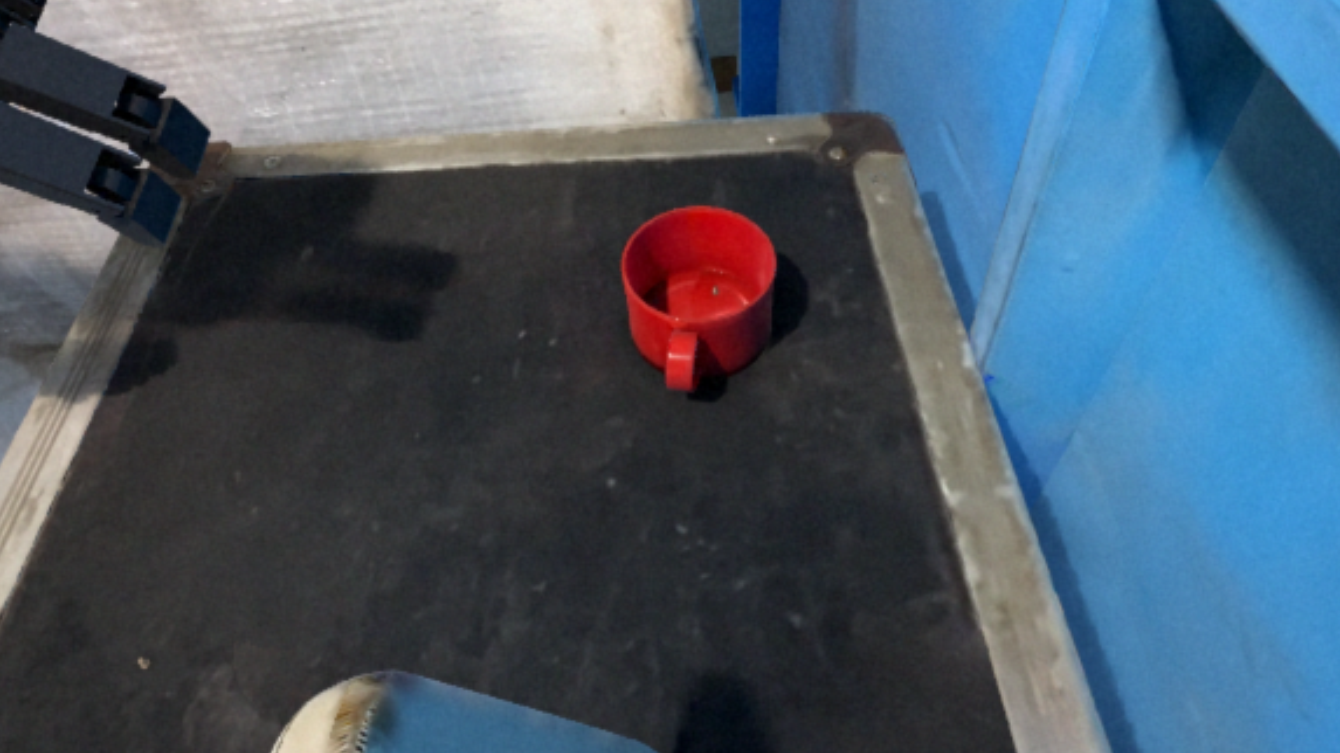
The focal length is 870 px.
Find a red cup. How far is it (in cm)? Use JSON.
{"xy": [702, 321], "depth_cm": 39.4}
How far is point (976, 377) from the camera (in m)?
0.428
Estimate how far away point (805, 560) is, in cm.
37.1
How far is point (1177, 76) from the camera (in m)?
0.299
